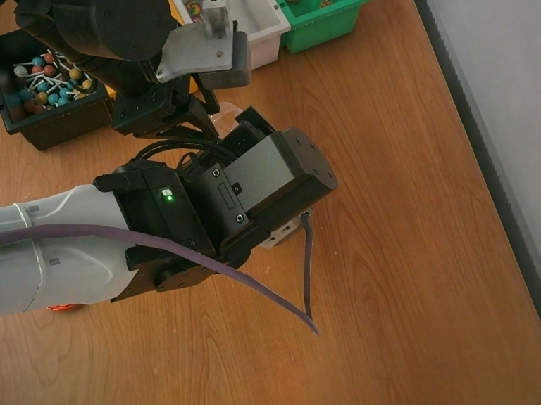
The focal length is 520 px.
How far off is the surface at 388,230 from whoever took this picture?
0.644 m
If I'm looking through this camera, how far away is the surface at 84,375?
0.570 m
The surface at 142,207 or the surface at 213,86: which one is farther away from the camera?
the surface at 213,86
